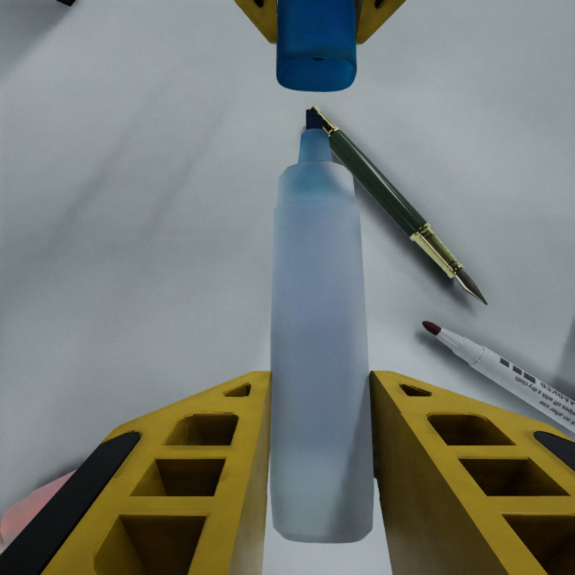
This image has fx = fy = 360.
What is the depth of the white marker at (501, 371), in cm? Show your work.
Physical size ≈ 1.1 cm
Edges: (495, 381), (508, 361)
Apparent size = √((508 − 495)² + (381 − 361)²) = 24 px
Depth = focal length × physical size ÷ apparent size = 360 × 1.1 ÷ 24 = 16.5 cm
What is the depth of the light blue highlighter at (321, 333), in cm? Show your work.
Physical size ≈ 11.1 cm
Edges: (321, 116), (321, 543)
Apparent size = 543 − 116 = 427 px
Depth = focal length × physical size ÷ apparent size = 360 × 11.1 ÷ 427 = 9.4 cm
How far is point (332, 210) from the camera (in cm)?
9.8
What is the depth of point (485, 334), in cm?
18.2
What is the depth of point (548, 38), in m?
0.22
